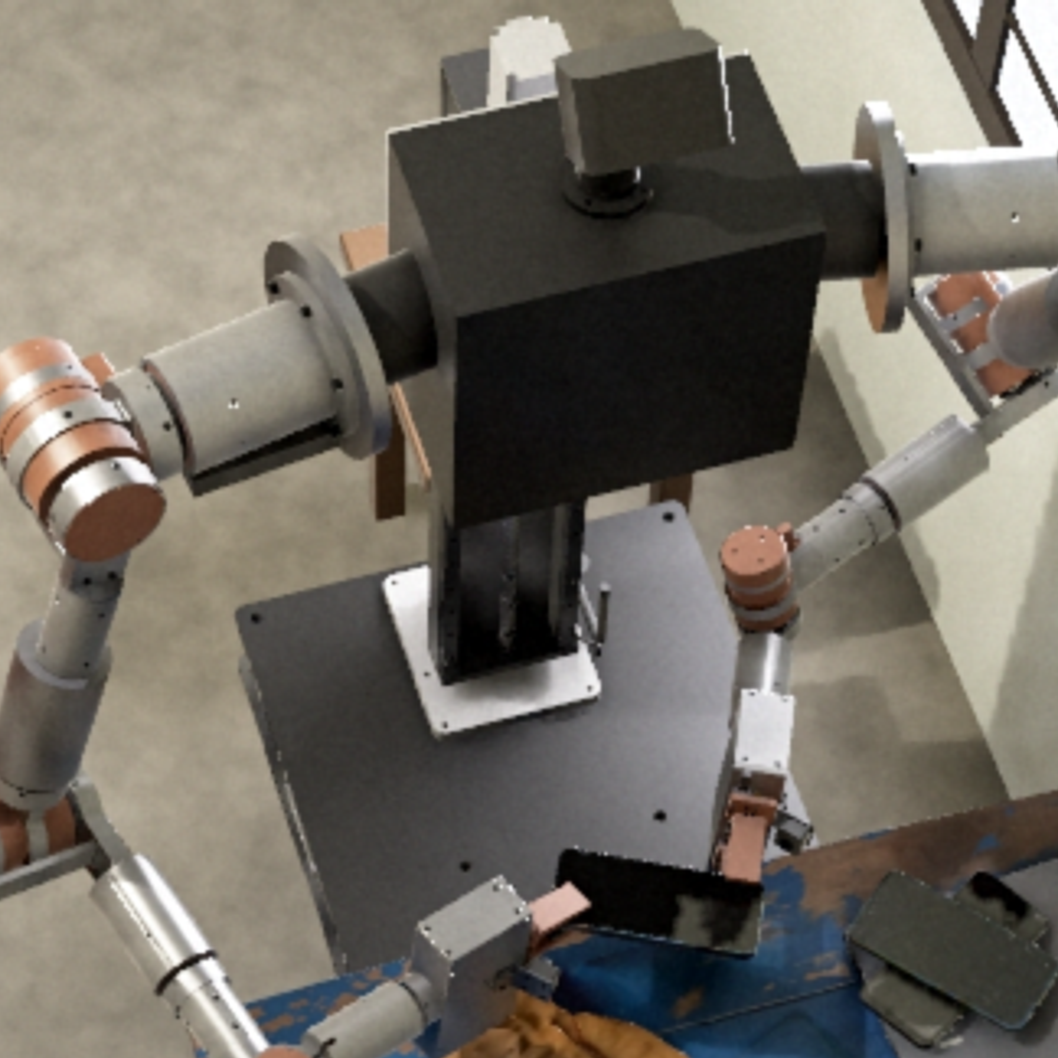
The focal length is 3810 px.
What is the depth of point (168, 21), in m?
4.649
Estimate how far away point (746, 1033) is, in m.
3.134
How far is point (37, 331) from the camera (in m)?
4.409
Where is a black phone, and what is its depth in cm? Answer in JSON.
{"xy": [893, 1004], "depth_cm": 311.7}
